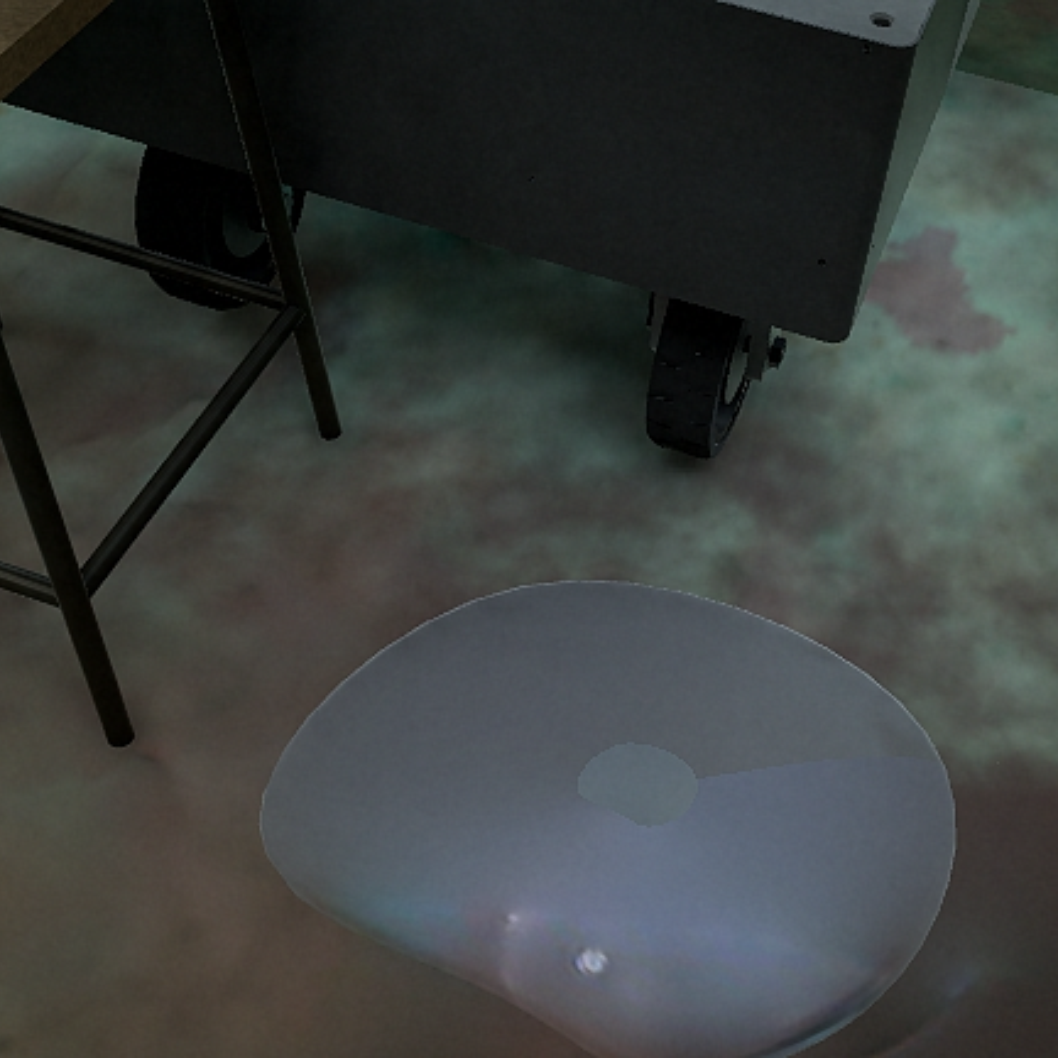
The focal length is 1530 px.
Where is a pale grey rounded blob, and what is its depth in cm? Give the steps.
Position in the image: (765, 909)
Edges: (357, 670), (913, 955)
Span in pixels = sqrt((913 - 357)^2 + (955 - 670)^2) = 625 px
Physical span: about 32.6 cm
Depth = focal length * physical span / span in pixels = 1530 * 32.6 / 625 = 79.8 cm
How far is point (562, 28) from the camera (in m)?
0.785
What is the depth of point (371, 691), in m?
0.818
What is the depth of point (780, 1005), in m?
0.727
